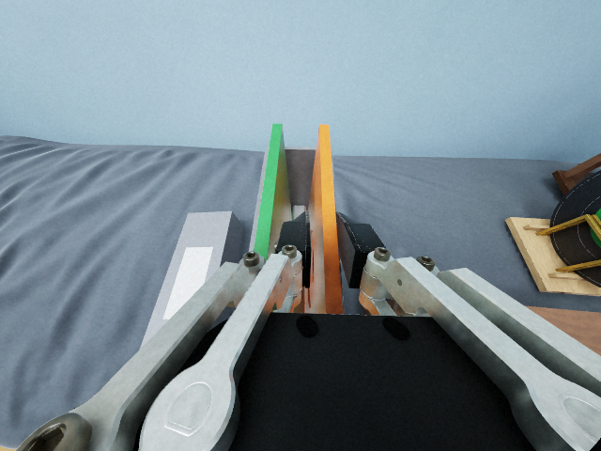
Query: What distance lies between the vinyl record at [577, 247] and the tips of the gripper?
Result: Approximately 41.6 cm.
Query: In the direction the gripper is pointing, how far off is the wooden rack at [549, 262]?
Result: 11.8 cm forward.
Query: how far do I still have to push forward to be even with point [418, 46]
Result: 30.9 cm from the fingertips.
Query: Which way is the wooden rack at [549, 262], left or right of the gripper jaws?
Result: It's right for the wooden rack at [549, 262].
